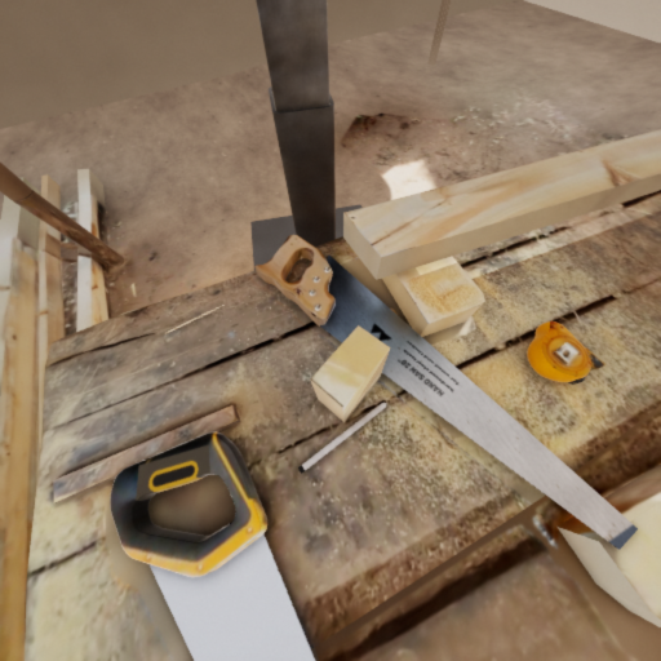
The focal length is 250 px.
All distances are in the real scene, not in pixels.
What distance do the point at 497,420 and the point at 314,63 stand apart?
709 millimetres

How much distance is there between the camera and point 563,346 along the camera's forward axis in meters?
0.323

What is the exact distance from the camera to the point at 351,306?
1.283 feet

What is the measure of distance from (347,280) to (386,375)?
16.9 cm

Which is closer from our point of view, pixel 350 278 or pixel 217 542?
pixel 217 542

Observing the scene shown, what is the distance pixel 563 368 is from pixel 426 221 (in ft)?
0.857

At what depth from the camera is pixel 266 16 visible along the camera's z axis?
1.410 ft

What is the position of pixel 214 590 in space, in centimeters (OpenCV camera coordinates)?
(-11.5, 25.9, 24.6)

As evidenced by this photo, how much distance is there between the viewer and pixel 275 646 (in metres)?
0.230

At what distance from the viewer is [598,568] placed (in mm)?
263

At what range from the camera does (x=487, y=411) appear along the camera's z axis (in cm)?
30.6

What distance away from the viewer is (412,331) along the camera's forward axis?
0.362 meters

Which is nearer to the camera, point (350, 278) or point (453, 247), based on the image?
point (453, 247)

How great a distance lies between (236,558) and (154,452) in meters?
0.155

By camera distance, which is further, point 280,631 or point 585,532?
point 585,532

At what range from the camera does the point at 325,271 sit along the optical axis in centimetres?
41.0

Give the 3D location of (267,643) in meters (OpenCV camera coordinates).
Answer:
(-0.059, 0.293, 0.231)

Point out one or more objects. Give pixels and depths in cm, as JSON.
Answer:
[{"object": "hand saw", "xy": [471, 415], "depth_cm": 30.6}, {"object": "brown wood strip", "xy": [107, 473], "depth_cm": 29.5}, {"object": "pencil", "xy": [302, 466], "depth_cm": 29.5}, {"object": "orange tape measure", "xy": [569, 356], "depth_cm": 31.7}, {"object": "small pale offcut block", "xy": [353, 378], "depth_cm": 25.0}, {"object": "pale wooden block", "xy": [451, 289], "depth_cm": 35.7}]
